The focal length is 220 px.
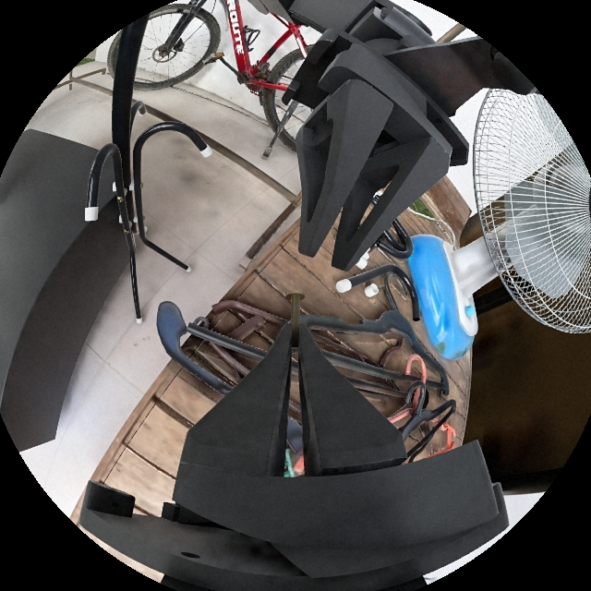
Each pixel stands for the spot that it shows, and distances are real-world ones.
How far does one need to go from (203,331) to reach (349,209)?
134mm

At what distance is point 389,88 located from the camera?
0.184 ft

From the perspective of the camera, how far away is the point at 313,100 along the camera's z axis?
0.316ft

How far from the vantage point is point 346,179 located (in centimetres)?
7.5

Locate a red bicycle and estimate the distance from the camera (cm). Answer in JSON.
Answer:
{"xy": [267, 90], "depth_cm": 71.0}

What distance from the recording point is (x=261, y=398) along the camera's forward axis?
0.170ft

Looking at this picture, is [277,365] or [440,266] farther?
[440,266]

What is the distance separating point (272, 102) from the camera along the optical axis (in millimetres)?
771

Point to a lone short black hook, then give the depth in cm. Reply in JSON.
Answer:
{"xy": [380, 271], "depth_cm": 30.2}

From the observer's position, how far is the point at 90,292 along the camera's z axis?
0.913 ft

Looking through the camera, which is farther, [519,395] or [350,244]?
[519,395]

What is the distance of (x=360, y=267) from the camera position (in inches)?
11.49

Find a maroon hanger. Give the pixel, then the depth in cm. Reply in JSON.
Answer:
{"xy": [243, 331], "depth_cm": 18.3}

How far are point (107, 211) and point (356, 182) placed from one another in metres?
0.368

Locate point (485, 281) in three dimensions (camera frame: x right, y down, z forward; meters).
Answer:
(0.371, -0.028, 0.315)

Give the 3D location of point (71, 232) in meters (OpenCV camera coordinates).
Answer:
(-0.325, -0.092, 0.189)

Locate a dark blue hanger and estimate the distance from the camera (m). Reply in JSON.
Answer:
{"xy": [174, 317], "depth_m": 0.153}

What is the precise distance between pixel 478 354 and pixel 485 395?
162mm

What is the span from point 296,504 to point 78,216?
405 mm

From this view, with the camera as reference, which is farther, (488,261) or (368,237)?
(488,261)

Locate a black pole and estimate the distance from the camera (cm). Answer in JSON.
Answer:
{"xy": [123, 136], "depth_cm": 15.3}

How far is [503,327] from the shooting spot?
51.0cm
